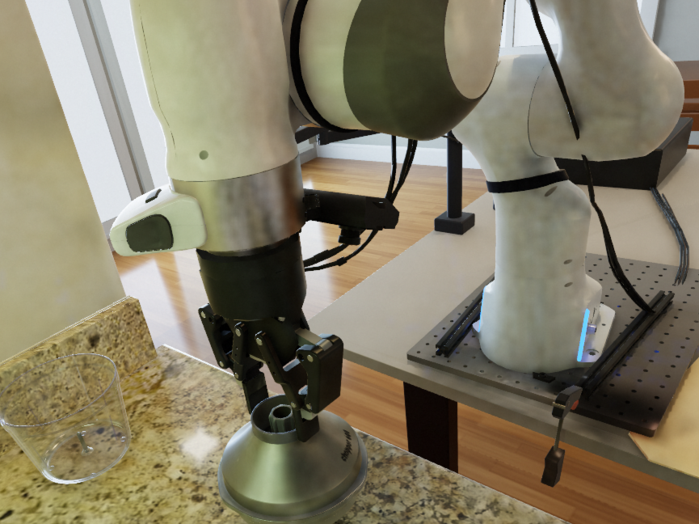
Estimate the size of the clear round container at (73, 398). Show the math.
Real size ≈ 15.6 cm
Opposite edges: (45, 362), (85, 481)
Size in pixels = sqrt((85 - 45)^2 + (481 - 362)^2) = 126 px
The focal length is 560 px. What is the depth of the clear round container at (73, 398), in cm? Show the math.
Distance from the camera = focal length * real size / size in pixels = 560 * 15.6 / 126 = 69.3 cm
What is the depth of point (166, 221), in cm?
35.7
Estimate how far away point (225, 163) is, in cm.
33.2
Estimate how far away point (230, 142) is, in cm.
32.9
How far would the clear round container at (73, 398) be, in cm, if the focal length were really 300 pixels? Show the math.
Distance from the camera = focal length * real size / size in pixels = 300 * 15.6 / 126 = 37.1 cm
